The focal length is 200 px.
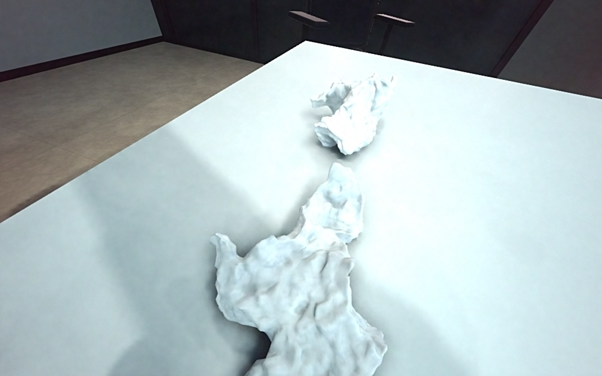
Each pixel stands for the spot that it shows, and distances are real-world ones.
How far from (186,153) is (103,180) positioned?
0.04 metres

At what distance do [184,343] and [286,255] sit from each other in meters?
0.04

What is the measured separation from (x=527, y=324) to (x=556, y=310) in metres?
0.02

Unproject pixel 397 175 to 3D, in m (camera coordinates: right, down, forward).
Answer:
(0.065, -0.009, 0.139)

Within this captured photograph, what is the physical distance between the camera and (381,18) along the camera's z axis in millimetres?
1230

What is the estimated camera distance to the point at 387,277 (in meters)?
0.09

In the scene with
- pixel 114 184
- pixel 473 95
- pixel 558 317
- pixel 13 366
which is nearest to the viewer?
pixel 13 366

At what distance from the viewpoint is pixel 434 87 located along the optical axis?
10.36 inches

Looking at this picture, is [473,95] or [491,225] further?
[473,95]

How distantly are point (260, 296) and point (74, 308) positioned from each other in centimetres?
6.8

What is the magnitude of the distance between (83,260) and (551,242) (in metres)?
0.23

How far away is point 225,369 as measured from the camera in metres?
0.07

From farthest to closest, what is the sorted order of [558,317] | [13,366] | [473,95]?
[473,95] > [558,317] > [13,366]

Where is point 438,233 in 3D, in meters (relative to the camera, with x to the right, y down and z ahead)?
(0.074, 0.024, 0.110)

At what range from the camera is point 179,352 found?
2.67 inches

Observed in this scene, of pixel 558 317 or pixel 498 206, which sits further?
pixel 498 206

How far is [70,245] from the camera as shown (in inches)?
3.47

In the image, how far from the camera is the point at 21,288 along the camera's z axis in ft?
0.25

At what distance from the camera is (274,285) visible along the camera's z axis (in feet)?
0.23

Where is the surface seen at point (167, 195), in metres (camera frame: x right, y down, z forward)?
(-0.072, 0.004, 0.110)

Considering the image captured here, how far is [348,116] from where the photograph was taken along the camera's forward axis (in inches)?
5.19

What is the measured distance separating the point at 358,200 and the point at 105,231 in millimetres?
117

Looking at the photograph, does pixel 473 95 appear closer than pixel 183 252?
No
